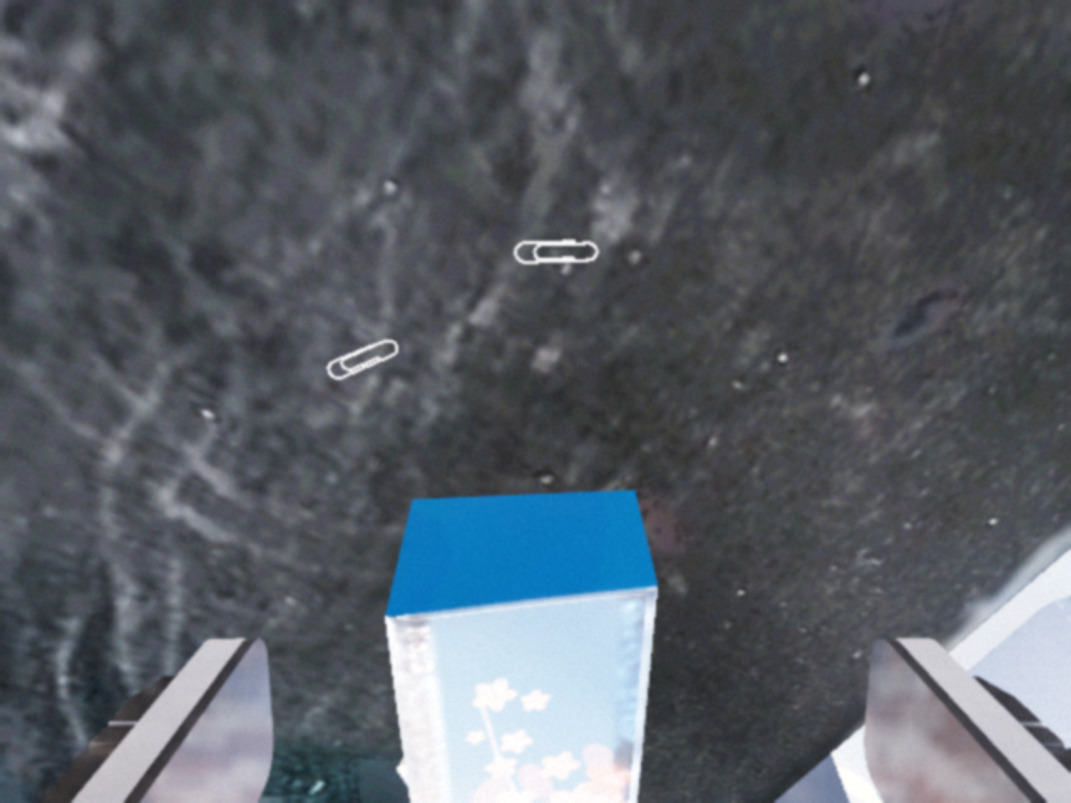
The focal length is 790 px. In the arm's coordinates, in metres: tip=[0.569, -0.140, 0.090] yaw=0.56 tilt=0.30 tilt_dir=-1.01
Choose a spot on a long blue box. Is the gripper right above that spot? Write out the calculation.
Long blue box: at (548, 685)
Spot straight below the gripper: (549, 287)
Offset right in the image ≈ -0.003 m
Offset up in the image ≈ -0.030 m
Image right, in the arm's axes = (cos(yaw), sin(yaw)) = (cos(0.56), sin(0.56)) = (0.847, 0.531)
Image up, in the arm's axes = (-sin(yaw), cos(yaw)) = (-0.531, 0.847)
Move = offset right × image right + offset up × image up = -0.003 × (0.847, 0.531) + (-0.030) × (-0.531, 0.847) = (0.013, -0.027) m
Goal = tip + move = (0.569, -0.140) + (0.013, -0.027) = (0.582, -0.167) m
Length of the move = √(0.013² + (-0.027)²) = 0.030 m
Lined up (within 0.02 m)? 0.030 ≥ 0.02, so no
